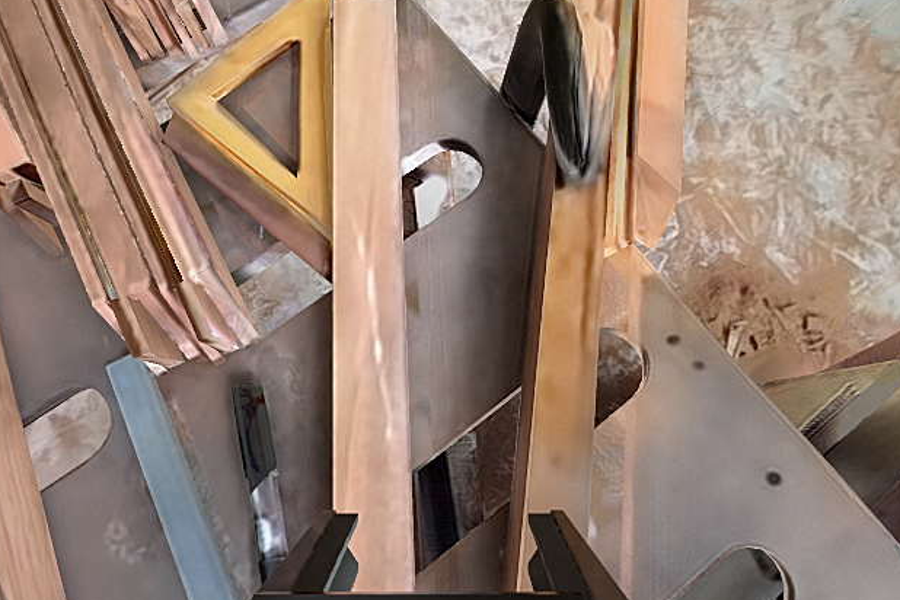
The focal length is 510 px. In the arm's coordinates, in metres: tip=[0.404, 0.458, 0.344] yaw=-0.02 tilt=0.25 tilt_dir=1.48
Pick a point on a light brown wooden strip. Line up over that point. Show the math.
Light brown wooden strip: pixel (363, 312)
Spot straight below the gripper: (442, 469)
Offset right in the picture: about -0.040 m
Offset up in the picture: about 0.093 m
Picture right, in the arm's axes = (cos(yaw), sin(yaw)) = (cos(-0.02), sin(-0.02)) = (1.000, -0.020)
Picture up, in the arm's axes = (-sin(yaw), cos(yaw)) = (0.020, 1.000)
Move = offset right * picture right + offset up * picture up = -0.040 * (1.000, -0.020) + 0.093 * (0.020, 1.000) = (-0.038, 0.094) m
Goal = tip + move = (0.404, 0.458) + (-0.038, 0.094) = (0.366, 0.552) m
Distance to move = sqrt((-0.038)^2 + 0.094^2) = 0.101 m
Already lined up (within 0.02 m)? 0.101 >= 0.02, so no
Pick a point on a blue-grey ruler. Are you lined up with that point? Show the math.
Blue-grey ruler: pixel (194, 555)
Spot straight below the gripper: (442, 469)
Offset right in the picture: about -0.123 m
Offset up in the picture: about -0.023 m
Picture right, in the arm's axes = (cos(yaw), sin(yaw)) = (cos(-0.02), sin(-0.02)) = (1.000, -0.020)
Picture up, in the arm's axes = (-sin(yaw), cos(yaw)) = (0.020, 1.000)
Move = offset right * picture right + offset up * picture up = -0.123 * (1.000, -0.020) + (-0.023) * (0.020, 1.000) = (-0.123, -0.021) m
Goal = tip + move = (0.404, 0.458) + (-0.123, -0.021) = (0.281, 0.437) m
Distance to move = sqrt((-0.123)^2 + (-0.021)^2) = 0.125 m
Lined up (within 0.02 m)? 0.125 >= 0.02, so no
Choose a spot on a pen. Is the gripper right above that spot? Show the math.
Pen: pixel (267, 485)
Spot straight below the gripper: (442, 469)
Offset right in the picture: about -0.087 m
Offset up in the picture: about 0.009 m (measured in the arm's xy plane; from this camera angle, the point appears below the landing spot)
Picture right, in the arm's axes = (cos(yaw), sin(yaw)) = (cos(-0.02), sin(-0.02)) = (1.000, -0.020)
Picture up, in the arm's axes = (-sin(yaw), cos(yaw)) = (0.020, 1.000)
Move = offset right * picture right + offset up * picture up = -0.087 * (1.000, -0.020) + 0.009 * (0.020, 1.000) = (-0.087, 0.011) m
Goal = tip + move = (0.404, 0.458) + (-0.087, 0.011) = (0.317, 0.469) m
Distance to move = sqrt((-0.087)^2 + 0.011^2) = 0.088 m
Lined up (within 0.02 m)? 0.088 >= 0.02, so no
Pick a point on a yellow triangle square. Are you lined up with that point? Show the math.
Yellow triangle square: pixel (294, 24)
Spot straight below the gripper: (442, 469)
Offset right in the picture: about -0.092 m
Offset up in the picture: about 0.281 m
Picture right, in the arm's axes = (cos(yaw), sin(yaw)) = (cos(-0.02), sin(-0.02)) = (1.000, -0.020)
Picture up, in the arm's axes = (-sin(yaw), cos(yaw)) = (0.020, 1.000)
Move = offset right * picture right + offset up * picture up = -0.092 * (1.000, -0.020) + 0.281 * (0.020, 1.000) = (-0.086, 0.283) m
Goal = tip + move = (0.404, 0.458) + (-0.086, 0.283) = (0.318, 0.741) m
Distance to move = sqrt((-0.086)^2 + 0.283^2) = 0.296 m
Lined up (within 0.02 m)? 0.296 >= 0.02, so no
